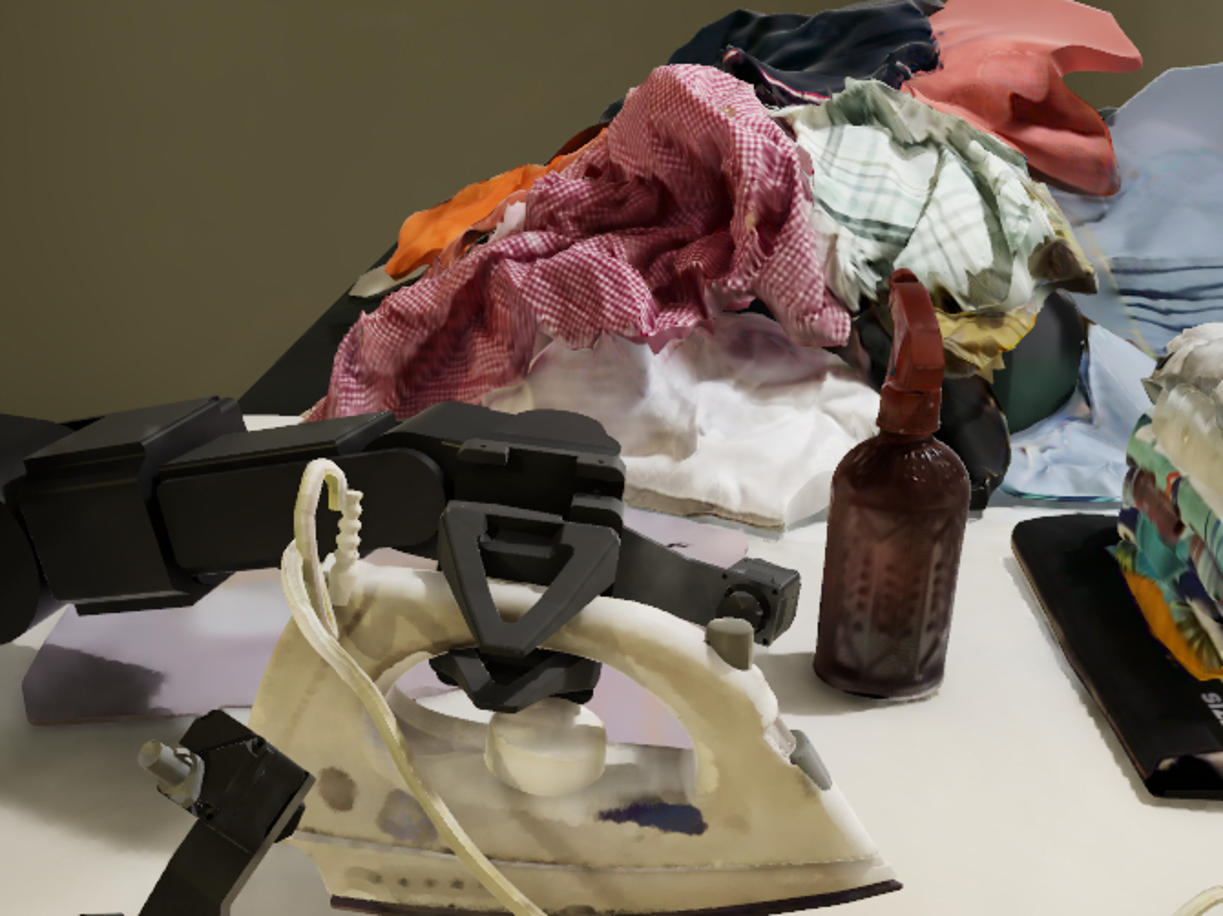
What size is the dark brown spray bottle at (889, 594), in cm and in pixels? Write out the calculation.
True size ~ 14.4 cm
Opposite edges: (880, 700), (905, 434)
Size in pixels = sqrt((905 - 880)**2 + (700 - 434)**2) = 267 px
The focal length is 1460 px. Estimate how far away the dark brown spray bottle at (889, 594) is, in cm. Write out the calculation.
Distance from the camera = focal length * true size / size in pixels = 1460 * 14.4 / 267 = 78.7 cm
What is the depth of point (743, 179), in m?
0.974
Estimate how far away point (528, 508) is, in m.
0.570
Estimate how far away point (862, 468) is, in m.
0.759
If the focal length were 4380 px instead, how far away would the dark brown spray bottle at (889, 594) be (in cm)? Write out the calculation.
Distance from the camera = focal length * true size / size in pixels = 4380 * 14.4 / 267 = 236.2 cm
